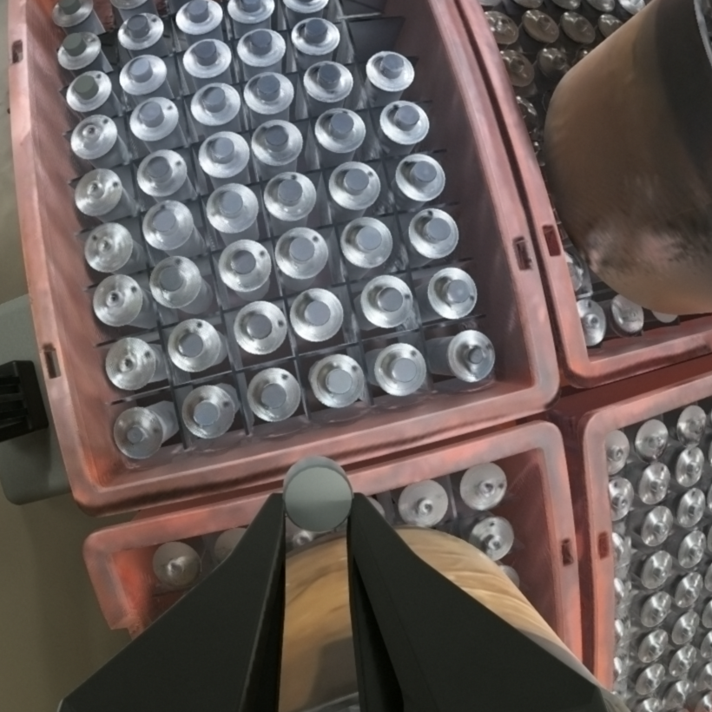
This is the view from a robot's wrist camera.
What depth does the camera see the point at (145, 502) at?
10.8 inches
What depth does the camera see the point at (433, 169) at?
12.8 inches
What depth does the camera see the point at (326, 495) at?
4.3 inches
What depth does the camera see the point at (147, 418) at?
12.3 inches
